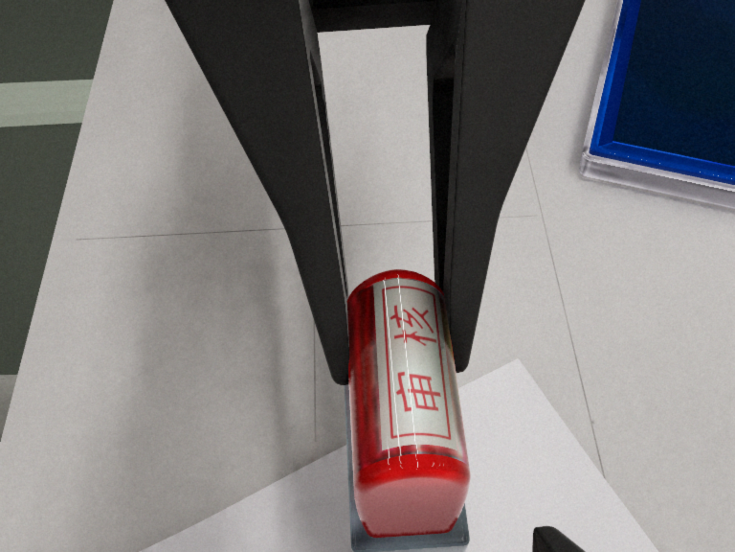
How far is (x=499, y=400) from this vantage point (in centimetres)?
23.2

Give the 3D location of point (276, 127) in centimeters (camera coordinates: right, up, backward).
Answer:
(-1.4, 2.3, -10.6)

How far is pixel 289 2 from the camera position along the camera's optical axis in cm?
9.8

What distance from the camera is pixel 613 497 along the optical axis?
0.213 m

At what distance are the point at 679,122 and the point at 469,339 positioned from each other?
0.662 ft

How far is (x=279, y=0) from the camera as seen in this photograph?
0.321ft

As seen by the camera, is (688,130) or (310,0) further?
(688,130)

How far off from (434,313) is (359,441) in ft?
0.087

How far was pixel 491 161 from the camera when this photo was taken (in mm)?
113

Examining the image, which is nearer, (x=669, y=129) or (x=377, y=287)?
(x=377, y=287)

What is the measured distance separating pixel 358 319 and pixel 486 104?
44mm

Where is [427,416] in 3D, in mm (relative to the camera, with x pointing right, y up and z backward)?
(10, -23, -112)

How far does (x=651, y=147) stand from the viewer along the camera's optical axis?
0.274 m

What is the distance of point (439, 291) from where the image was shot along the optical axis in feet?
0.429

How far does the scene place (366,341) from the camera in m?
0.122

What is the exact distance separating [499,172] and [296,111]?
0.035 meters
